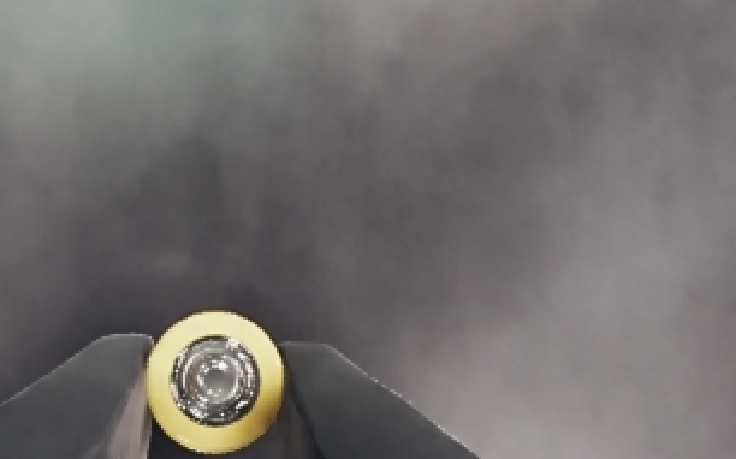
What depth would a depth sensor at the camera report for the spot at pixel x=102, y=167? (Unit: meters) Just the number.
0.113
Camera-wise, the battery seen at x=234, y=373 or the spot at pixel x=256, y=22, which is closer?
battery seen at x=234, y=373
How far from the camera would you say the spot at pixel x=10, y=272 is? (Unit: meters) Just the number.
0.101
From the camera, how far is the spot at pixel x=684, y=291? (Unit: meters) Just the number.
0.133
